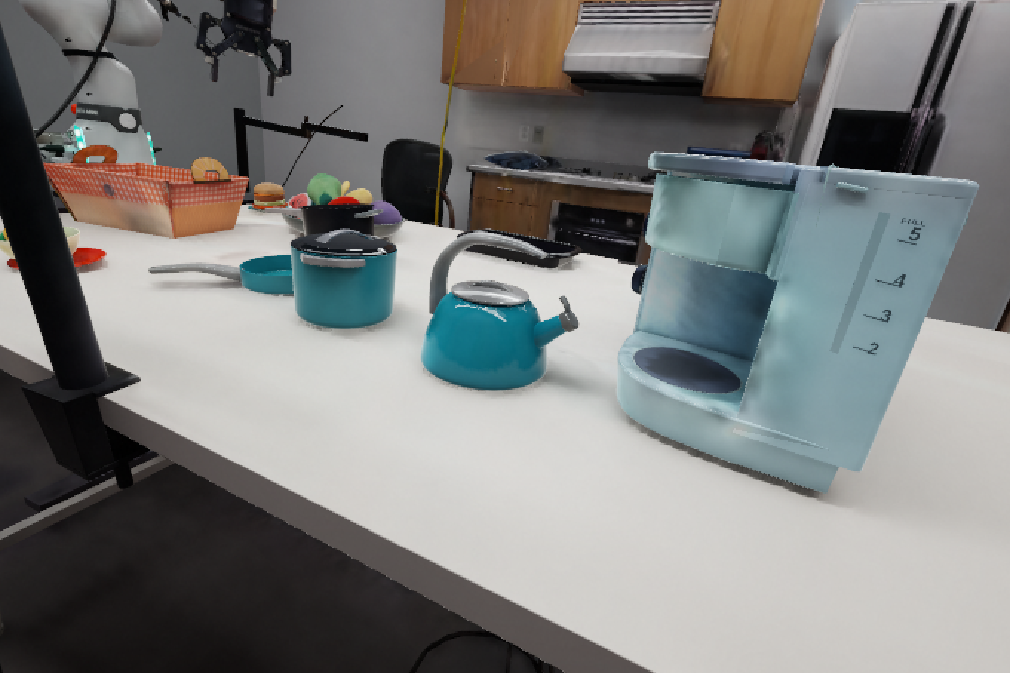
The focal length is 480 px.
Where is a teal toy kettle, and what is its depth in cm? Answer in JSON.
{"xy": [461, 340], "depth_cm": 41.0}
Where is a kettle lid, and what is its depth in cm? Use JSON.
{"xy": [476, 292], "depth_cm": 42.4}
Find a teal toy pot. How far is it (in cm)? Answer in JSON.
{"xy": [322, 300], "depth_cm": 49.4}
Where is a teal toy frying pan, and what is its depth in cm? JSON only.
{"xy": [264, 276], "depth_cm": 58.4}
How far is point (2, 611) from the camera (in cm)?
95.1
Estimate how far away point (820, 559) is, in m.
0.271
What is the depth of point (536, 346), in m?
0.430
